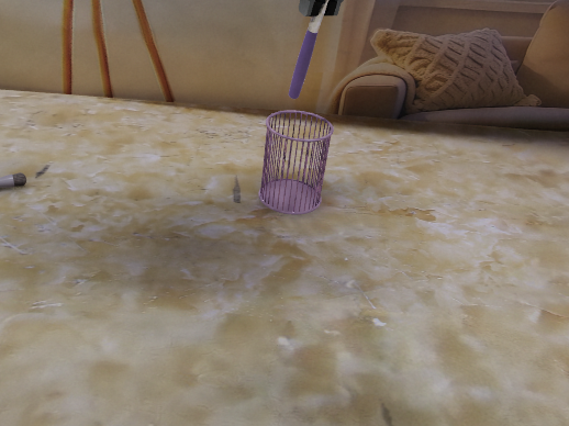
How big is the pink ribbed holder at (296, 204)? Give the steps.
Real size ≈ 12.5 cm
Opposite edges: (288, 213), (301, 110)
Size in the image = √((301 - 288)² + (213 - 110)²) = 104 px
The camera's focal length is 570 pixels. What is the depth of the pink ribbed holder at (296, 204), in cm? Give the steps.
Distance = focal length · real size / size in the image = 570 · 12.5 / 104 = 68.5 cm
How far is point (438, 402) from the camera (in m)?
0.460
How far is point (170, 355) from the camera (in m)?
0.464
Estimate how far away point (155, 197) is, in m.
0.658
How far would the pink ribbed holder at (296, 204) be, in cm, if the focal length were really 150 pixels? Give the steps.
Distance = focal length · real size / size in the image = 150 · 12.5 / 104 = 18.0 cm
